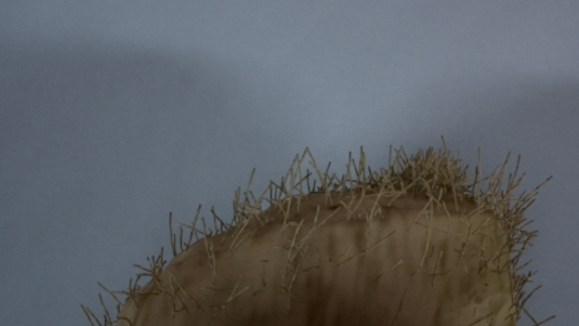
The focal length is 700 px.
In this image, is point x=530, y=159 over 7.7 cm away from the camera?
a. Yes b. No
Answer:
a. Yes
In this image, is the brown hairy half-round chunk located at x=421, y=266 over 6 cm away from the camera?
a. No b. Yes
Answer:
b. Yes
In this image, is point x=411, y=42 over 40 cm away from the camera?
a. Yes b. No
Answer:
b. No
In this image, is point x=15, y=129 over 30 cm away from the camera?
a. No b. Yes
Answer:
a. No
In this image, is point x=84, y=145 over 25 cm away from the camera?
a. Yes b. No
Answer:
b. No
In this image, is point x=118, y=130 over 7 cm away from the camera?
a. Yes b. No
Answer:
a. Yes
